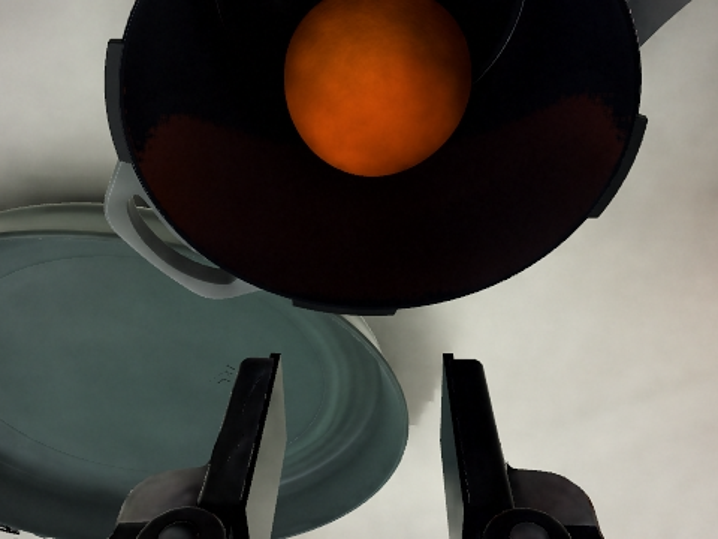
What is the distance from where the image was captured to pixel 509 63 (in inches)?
8.89

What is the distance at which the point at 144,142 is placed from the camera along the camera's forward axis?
164 mm

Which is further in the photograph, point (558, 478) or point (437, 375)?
point (437, 375)

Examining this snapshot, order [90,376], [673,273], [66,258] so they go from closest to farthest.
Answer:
[66,258]
[673,273]
[90,376]

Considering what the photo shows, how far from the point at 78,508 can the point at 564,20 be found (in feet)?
1.195

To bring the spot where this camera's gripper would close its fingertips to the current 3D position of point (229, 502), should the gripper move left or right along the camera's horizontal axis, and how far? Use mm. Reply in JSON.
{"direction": "left", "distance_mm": 19}

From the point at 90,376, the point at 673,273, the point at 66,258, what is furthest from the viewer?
the point at 90,376

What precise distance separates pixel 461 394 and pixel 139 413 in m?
0.279

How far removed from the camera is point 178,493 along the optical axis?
0.104 m

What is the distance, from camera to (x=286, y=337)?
12.51 inches

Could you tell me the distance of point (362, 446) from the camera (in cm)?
36.8

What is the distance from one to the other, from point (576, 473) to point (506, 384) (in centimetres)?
11.0

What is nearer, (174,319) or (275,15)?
(275,15)

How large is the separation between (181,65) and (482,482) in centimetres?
14.4

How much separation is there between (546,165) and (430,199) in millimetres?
41

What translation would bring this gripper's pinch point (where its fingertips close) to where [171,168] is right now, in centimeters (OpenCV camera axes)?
(-4.8, -4.9, 4.2)

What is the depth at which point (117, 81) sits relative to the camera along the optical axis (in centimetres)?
14.5

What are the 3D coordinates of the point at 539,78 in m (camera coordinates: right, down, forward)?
(0.054, -0.058, 0.210)

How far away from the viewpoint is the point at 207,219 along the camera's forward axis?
0.608 feet

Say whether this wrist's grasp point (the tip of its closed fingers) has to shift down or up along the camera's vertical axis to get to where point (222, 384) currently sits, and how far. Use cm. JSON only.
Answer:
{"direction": "down", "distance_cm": 3.2}

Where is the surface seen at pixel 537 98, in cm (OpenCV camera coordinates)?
(5.3, -5.1, 20.8)

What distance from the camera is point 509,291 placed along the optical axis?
30.9cm

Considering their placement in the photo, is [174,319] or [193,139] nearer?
[193,139]

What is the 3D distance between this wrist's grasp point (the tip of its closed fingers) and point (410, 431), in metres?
0.265

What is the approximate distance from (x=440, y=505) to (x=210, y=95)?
33.3 cm

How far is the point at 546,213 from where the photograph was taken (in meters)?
0.185

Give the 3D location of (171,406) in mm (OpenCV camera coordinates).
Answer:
(-94, 69, 355)
